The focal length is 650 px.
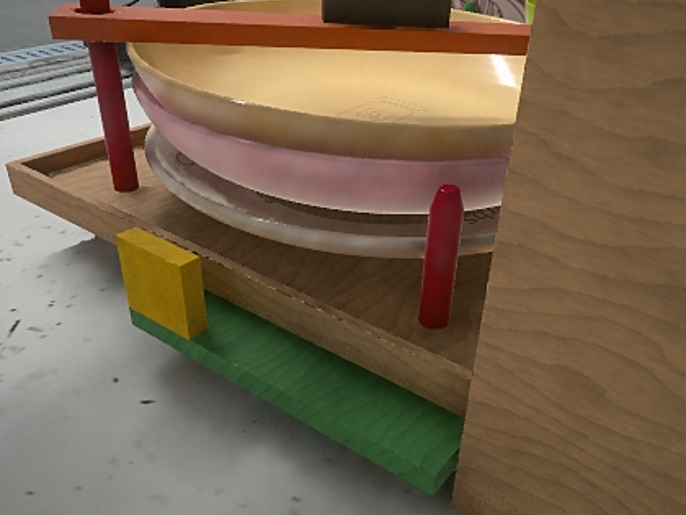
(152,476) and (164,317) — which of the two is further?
(164,317)

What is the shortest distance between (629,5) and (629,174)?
2.8cm

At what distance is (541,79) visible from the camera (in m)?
0.117

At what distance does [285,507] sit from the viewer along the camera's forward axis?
181mm

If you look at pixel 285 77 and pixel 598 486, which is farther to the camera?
pixel 285 77

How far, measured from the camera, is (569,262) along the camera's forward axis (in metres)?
0.127

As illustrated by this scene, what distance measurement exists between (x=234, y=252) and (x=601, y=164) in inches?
6.03

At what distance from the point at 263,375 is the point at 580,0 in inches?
5.26

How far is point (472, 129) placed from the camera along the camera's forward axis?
18.8 centimetres

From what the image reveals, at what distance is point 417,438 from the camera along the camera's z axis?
0.174m

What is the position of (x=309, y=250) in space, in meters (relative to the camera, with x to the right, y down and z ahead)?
(-0.012, -0.002, 0.244)

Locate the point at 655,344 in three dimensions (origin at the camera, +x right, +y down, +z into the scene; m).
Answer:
(0.061, 0.017, 0.122)

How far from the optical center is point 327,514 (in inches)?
7.04

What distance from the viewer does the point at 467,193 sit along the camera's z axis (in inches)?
7.96

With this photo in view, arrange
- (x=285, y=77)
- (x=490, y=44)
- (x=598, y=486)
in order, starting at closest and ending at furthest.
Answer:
(x=598, y=486), (x=490, y=44), (x=285, y=77)

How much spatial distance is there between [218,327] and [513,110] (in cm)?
17.4

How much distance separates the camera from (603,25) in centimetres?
10.7
